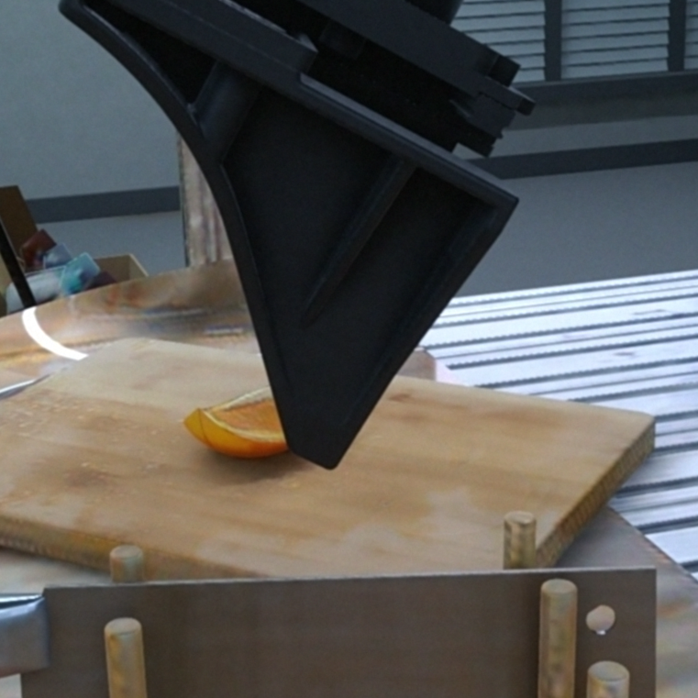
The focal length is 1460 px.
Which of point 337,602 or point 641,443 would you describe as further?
point 641,443

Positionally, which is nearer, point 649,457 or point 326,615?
point 326,615

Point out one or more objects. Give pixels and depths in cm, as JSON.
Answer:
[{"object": "wooden rack", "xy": [552, 686], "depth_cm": 38.5}]

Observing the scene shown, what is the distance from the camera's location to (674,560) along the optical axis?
62.5 cm

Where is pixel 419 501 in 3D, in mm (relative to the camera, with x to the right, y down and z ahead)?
(31, 68, 649)

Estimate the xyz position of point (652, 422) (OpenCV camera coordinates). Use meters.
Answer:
(0.152, 0.037, 0.730)

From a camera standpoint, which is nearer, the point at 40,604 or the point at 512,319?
the point at 40,604

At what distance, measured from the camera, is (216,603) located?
0.406 metres

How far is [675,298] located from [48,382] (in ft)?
1.428

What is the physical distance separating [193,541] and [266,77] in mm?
359

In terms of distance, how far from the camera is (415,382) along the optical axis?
0.798 meters

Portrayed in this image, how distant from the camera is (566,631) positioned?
0.380 metres

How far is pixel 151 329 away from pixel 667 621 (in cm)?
42.1

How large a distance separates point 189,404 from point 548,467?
0.669ft

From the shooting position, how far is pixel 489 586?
1.337ft

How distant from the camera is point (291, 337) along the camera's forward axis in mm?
327

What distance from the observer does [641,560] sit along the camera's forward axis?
626 mm

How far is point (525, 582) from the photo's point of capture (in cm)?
40.8
